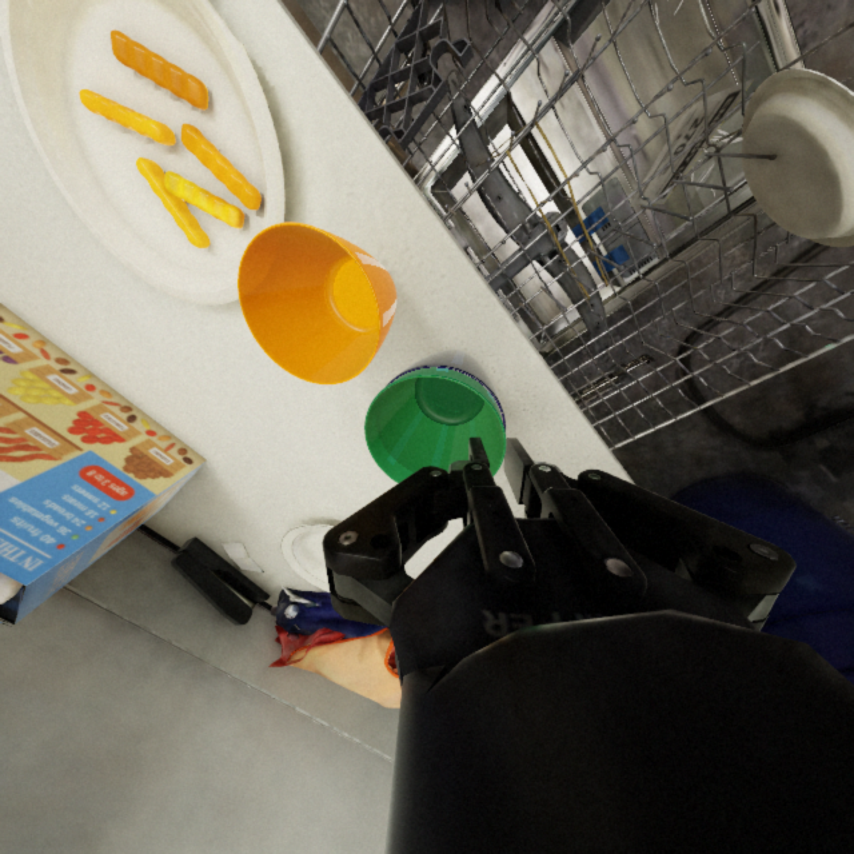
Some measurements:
What's the grasp width for the orange cup @ x=319, y=340? -> The orange cup @ x=319, y=340: about 8.0 centimeters.
What distance separates the toy fry @ x=176, y=210 from the orange cup @ x=319, y=340? -> Looks like 13.3 centimeters.
